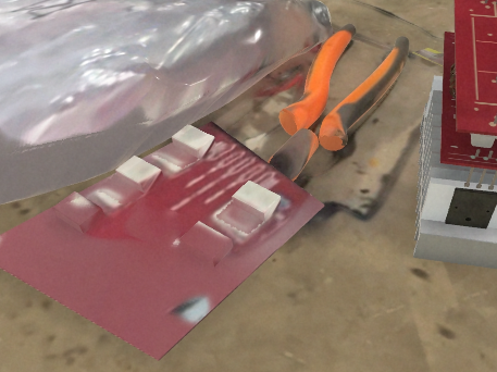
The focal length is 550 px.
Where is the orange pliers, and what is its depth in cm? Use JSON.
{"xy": [301, 149], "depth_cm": 32.4}
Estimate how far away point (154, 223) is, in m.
0.291
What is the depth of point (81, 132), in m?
0.289
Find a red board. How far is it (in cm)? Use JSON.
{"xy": [124, 225], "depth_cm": 29.1}
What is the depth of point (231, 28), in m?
0.338
